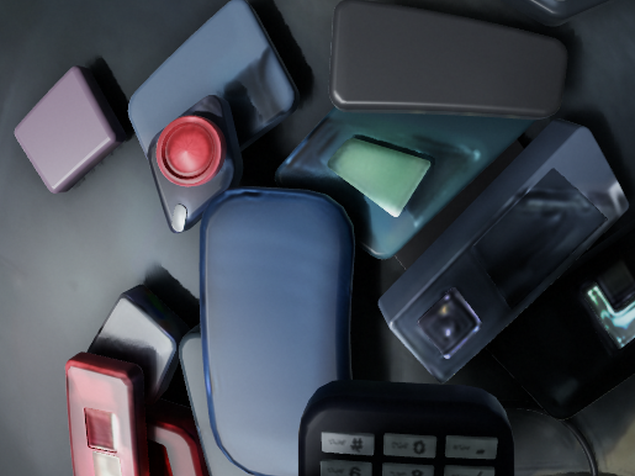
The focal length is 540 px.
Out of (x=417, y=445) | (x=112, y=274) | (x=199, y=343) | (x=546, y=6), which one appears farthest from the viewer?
(x=112, y=274)

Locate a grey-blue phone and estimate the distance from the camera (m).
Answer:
[464,266], 0.182 m

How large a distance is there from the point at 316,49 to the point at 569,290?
0.451 ft

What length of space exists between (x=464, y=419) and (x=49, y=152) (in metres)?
0.196

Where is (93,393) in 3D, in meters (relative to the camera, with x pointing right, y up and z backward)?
(-0.092, -0.059, -0.199)

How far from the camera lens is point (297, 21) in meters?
0.207

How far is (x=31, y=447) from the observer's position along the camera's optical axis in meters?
0.250

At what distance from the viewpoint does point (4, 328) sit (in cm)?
24.2

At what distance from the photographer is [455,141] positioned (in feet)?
0.619

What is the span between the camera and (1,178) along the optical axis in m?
0.232

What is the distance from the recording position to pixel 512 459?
11.1 cm

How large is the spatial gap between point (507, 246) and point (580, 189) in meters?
0.034

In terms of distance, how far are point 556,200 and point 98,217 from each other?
18.8 centimetres

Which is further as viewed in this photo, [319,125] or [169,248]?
[169,248]

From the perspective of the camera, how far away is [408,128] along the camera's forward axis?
0.190 m

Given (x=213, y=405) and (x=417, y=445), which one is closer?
(x=417, y=445)

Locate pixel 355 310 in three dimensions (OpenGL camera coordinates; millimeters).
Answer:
(16, -29, -219)

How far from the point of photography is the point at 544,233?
183 mm
